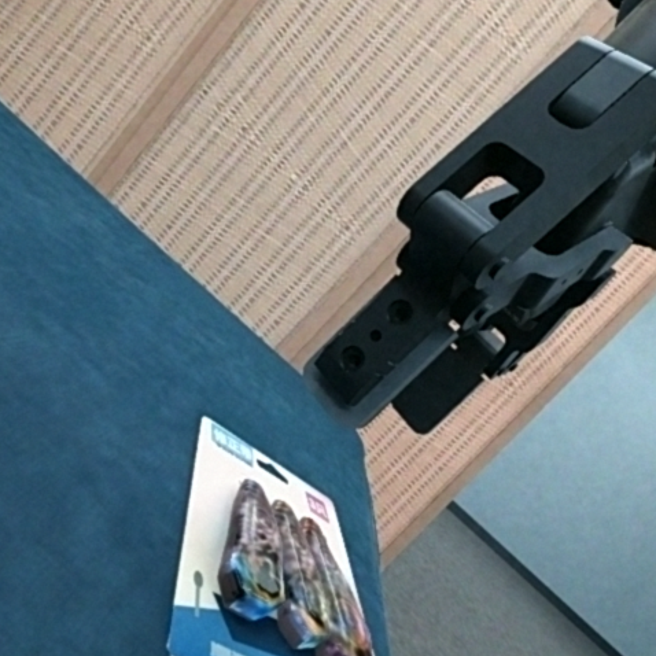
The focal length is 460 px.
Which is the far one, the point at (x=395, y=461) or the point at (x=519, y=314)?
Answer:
The point at (x=395, y=461).
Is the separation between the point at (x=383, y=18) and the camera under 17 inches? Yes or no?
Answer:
No.
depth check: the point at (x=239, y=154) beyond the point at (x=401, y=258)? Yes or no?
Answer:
Yes.
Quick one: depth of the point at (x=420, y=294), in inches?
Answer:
4.3 inches.
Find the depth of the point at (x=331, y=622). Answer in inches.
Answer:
8.9 inches.
